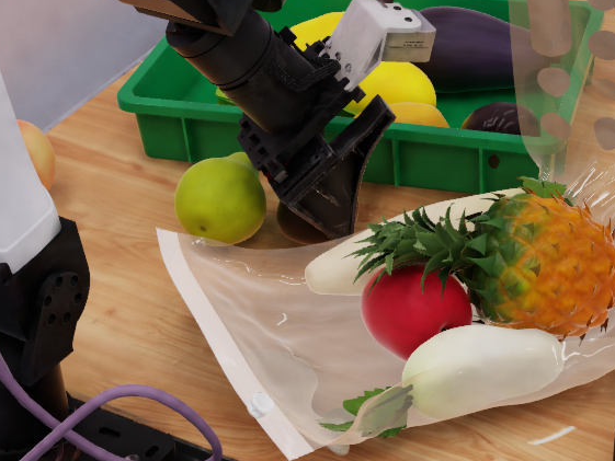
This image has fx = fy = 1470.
the food seen at (543, 265) distance to camera	93.8 centimeters
est. distance the food seen at (543, 265) to pixel (250, 136)	24.6 centimeters
pixel (93, 358) camera depth	103.3 centimeters
pixel (50, 271)/pixel (285, 71) farther from lens	pixel (285, 71)
